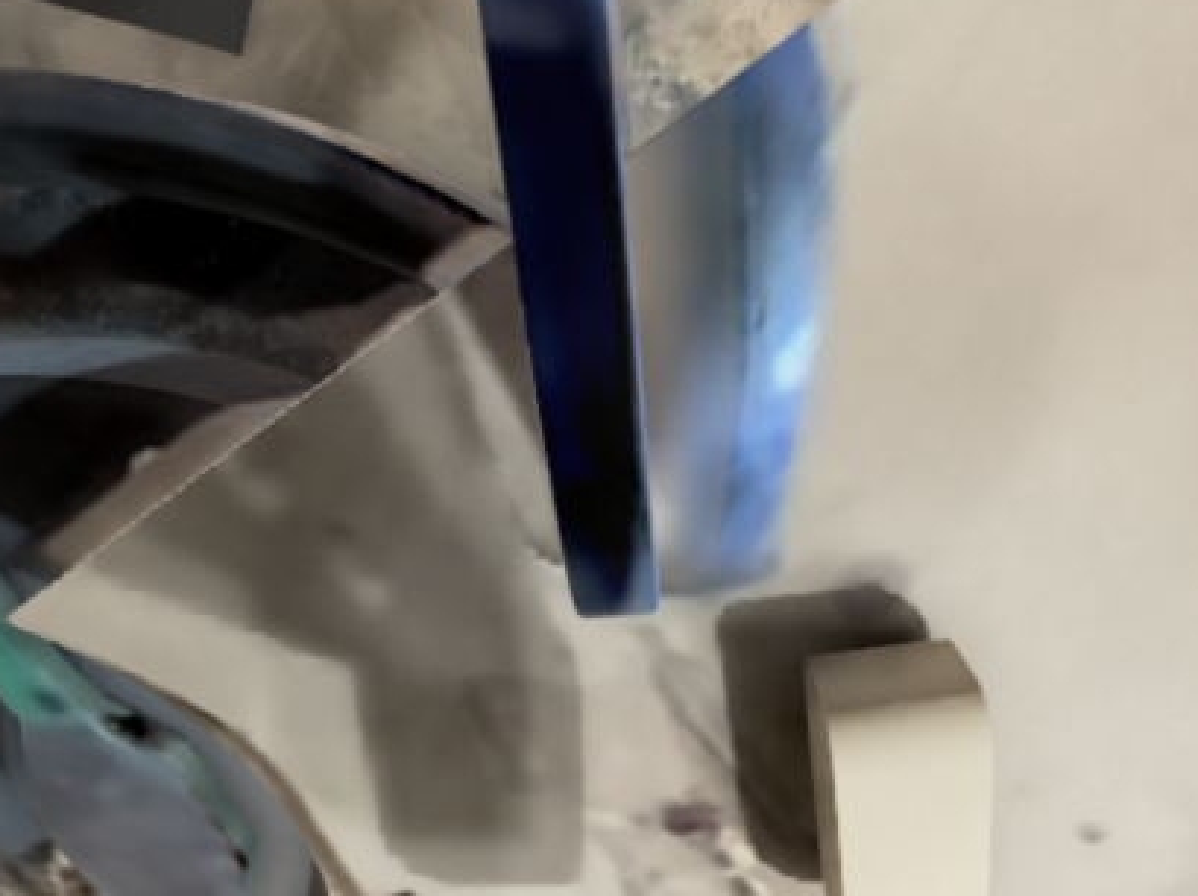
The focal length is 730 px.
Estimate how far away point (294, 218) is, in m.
0.12
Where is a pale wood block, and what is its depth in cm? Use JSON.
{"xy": [912, 821], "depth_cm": 11.1}
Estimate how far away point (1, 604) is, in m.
0.13
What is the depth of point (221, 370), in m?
0.13
